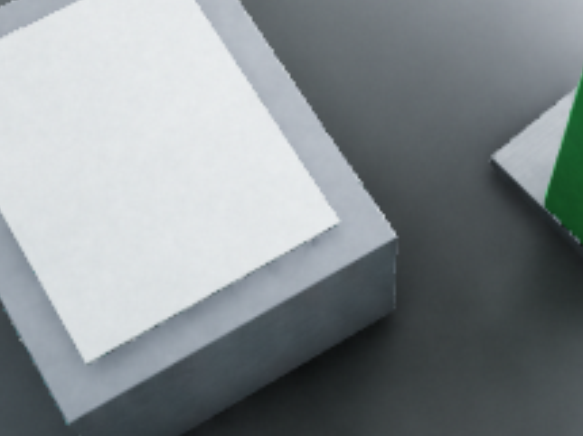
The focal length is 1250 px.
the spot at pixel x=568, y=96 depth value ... 0.542m
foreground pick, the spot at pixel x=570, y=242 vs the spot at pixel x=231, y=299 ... the spot at pixel x=231, y=299
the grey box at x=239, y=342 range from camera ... 0.447m
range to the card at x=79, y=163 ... 0.460m
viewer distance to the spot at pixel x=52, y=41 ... 0.481m
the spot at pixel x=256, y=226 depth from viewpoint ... 0.446m
